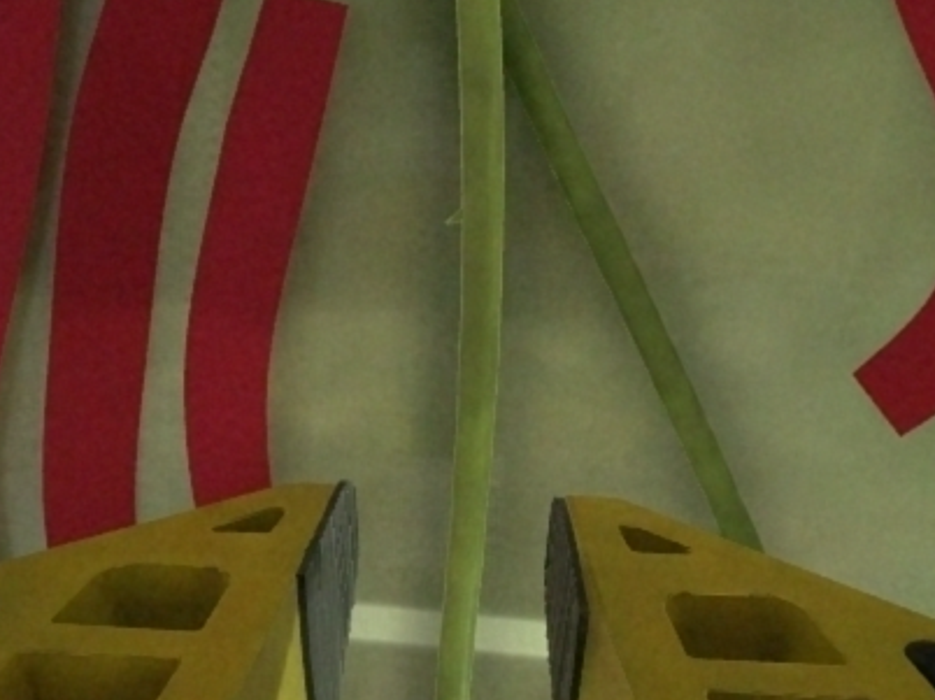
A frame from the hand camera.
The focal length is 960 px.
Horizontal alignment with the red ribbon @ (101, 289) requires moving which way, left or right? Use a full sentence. Horizontally, the red ribbon @ (101, 289) is offset from the gripper to the left.
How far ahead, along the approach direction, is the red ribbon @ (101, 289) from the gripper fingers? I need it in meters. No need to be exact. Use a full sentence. Depth-wise, along the approach, the red ribbon @ (101, 289) lies in front of the fingers by 0.03 m.
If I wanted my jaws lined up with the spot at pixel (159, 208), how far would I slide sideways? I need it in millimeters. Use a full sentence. Measured sideways from the fingers, the position of the spot at pixel (159, 208) is 38 mm to the left.
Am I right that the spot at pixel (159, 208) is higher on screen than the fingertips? Yes.
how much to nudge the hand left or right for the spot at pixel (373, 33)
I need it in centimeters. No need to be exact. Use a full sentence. The left-right offset of the spot at pixel (373, 33) with respect to the end effector is 1 cm to the left.
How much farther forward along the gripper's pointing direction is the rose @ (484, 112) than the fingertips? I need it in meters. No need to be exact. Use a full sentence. Along the gripper's pointing direction, the rose @ (484, 112) lies ahead of the fingertips by 0.03 m.
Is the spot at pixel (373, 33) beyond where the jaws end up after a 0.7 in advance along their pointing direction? Yes
